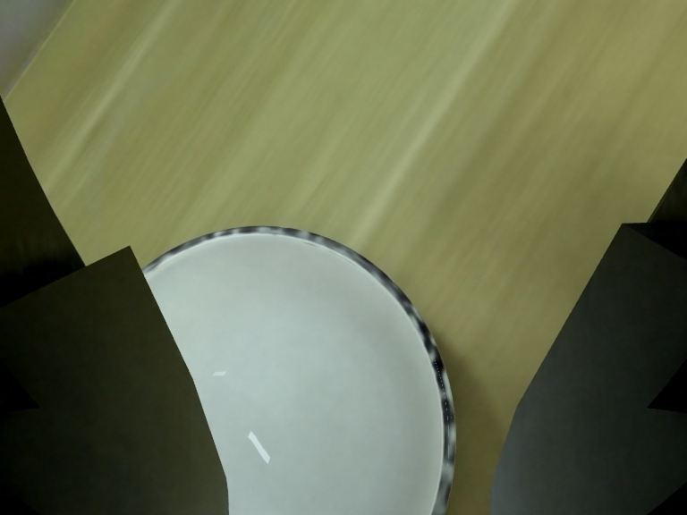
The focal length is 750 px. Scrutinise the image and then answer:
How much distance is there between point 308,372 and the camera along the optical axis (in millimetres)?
246

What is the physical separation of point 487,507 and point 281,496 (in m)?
0.07

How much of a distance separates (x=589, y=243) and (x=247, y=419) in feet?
0.41

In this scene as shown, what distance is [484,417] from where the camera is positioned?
0.24 metres

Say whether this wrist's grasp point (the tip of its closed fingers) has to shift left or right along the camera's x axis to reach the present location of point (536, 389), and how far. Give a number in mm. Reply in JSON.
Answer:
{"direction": "right", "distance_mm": 18}

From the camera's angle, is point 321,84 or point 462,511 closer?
point 462,511

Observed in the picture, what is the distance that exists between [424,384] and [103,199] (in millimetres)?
165

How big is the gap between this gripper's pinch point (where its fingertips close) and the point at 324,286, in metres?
0.13

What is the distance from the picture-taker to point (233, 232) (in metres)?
0.21

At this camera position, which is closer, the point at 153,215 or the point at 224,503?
the point at 224,503

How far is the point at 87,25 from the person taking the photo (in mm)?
333

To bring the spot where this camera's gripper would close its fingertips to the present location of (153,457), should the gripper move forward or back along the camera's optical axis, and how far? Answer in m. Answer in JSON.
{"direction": "back", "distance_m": 0.035}

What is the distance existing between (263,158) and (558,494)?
234 mm

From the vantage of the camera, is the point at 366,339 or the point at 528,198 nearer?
the point at 366,339

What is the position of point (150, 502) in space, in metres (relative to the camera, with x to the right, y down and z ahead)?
(-0.016, 0.021, 0.064)

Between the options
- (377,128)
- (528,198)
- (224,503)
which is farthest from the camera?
(377,128)

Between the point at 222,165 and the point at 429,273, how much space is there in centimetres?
9.4

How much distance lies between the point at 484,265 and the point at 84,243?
15.9cm

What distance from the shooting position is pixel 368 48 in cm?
28.9

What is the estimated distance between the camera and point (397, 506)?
21.5 centimetres

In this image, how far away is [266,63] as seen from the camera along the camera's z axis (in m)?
0.30

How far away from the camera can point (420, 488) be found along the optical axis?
20.6 cm

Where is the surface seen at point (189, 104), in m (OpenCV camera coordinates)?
(-0.063, -0.062, 0.306)

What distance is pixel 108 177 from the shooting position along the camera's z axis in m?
0.31

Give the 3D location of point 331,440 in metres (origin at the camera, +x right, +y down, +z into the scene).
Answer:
(-0.004, 0.058, 0.241)

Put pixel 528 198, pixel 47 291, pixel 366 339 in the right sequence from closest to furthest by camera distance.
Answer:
pixel 47 291
pixel 366 339
pixel 528 198

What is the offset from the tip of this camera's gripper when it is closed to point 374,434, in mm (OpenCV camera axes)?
(8, 27, 133)
